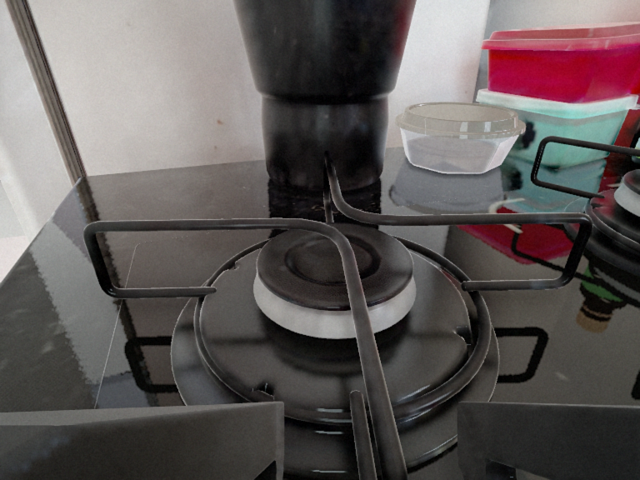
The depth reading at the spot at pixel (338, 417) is 117 millimetres.
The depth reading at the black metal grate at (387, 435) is 71 millimetres.
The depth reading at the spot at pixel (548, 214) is 156 millimetres.
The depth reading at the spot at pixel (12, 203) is 441 millimetres.
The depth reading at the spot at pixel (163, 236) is 260 millimetres.
